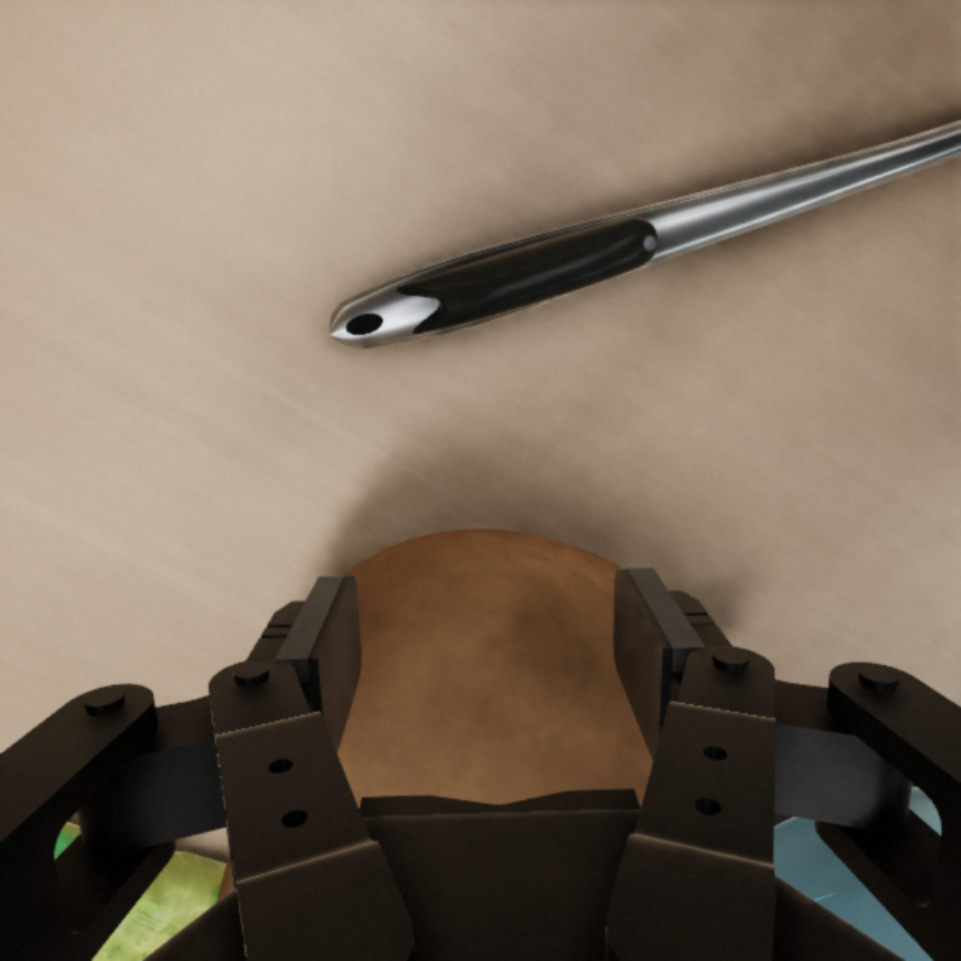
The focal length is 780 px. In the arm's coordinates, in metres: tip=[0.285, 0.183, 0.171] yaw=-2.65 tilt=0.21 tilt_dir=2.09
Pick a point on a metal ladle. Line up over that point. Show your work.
Metal ladle: at (476, 280)
Where the gripper would land: (476, 421)
Gap right in the picture ≈ 0.000 m
Gap up in the picture ≈ 0.047 m
Picture right, in the arm's axes = (cos(yaw), sin(yaw)) = (cos(-2.65), sin(-2.65)) = (-0.882, -0.472)
Picture up, in the arm's axes = (-sin(yaw), cos(yaw)) = (0.472, -0.882)
Move = gap right * picture right + gap up * picture up = 0.000 * (-0.882, -0.472) + 0.047 * (0.472, -0.882) = (0.022, -0.041) m
Goal = tip + move = (0.285, 0.183) + (0.022, -0.041) = (0.307, 0.142) m
Length of the move = sqrt(0.022^2 + (-0.041)^2) = 0.047 m
Already lined up (within 0.02 m)? 0.047 >= 0.02, so no
